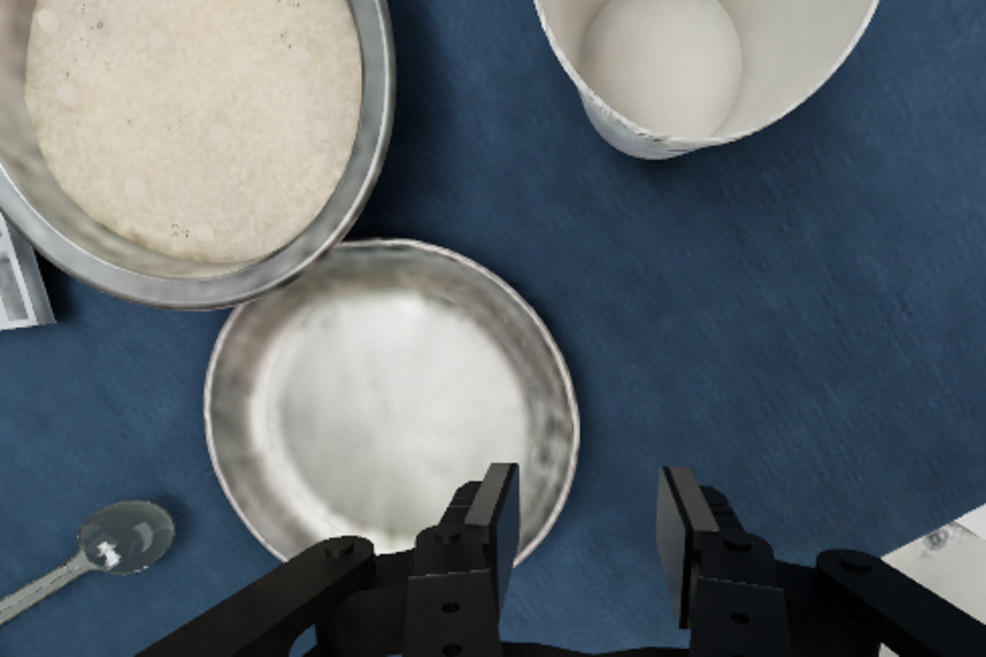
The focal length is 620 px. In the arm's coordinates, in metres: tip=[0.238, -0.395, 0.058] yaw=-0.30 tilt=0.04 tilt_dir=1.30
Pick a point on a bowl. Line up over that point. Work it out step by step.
Bowl: pixel (110, 3)
Going straight down, the gripper lands at: (587, 420)
Offset right in the picture ≈ -0.147 m
Offset up in the picture ≈ 0.134 m
Picture right, in the arm's axes = (cos(yaw), sin(yaw)) = (cos(-0.30), sin(-0.30)) = (0.955, -0.296)
Picture up, in the arm's axes = (-sin(yaw), cos(yaw)) = (0.296, 0.955)
Move = offset right × picture right + offset up × picture up = -0.147 × (0.955, -0.296) + 0.134 × (0.296, 0.955) = (-0.101, 0.171) m
Target = tip + move = (0.238, -0.395) + (-0.101, 0.171) = (0.137, -0.224) m
Distance to move = √((-0.101)² + 0.171²) = 0.199 m
Lined up already (within 0.02 m)? 0.199 ≥ 0.02, so no
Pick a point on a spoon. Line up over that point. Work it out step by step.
Spoon: pixel (118, 540)
Going straight down, the gripper lands at: (587, 420)
Offset right in the picture ≈ -0.193 m
Offset up in the picture ≈ -0.056 m
Picture right, in the arm's axes = (cos(yaw), sin(yaw)) = (cos(-0.30), sin(-0.30)) = (0.955, -0.296)
Picture up, in the arm's axes = (-sin(yaw), cos(yaw)) = (0.296, 0.955)
Move = offset right × picture right + offset up × picture up = -0.193 × (0.955, -0.296) + (-0.056) × (0.296, 0.955) = (-0.201, 0.004) m
Target = tip + move = (0.238, -0.395) + (-0.201, 0.004) = (0.037, -0.391) m
Distance to move = √((-0.201)² + 0.004²) = 0.201 m
Lined up already (within 0.02 m)? 0.201 ≥ 0.02, so no
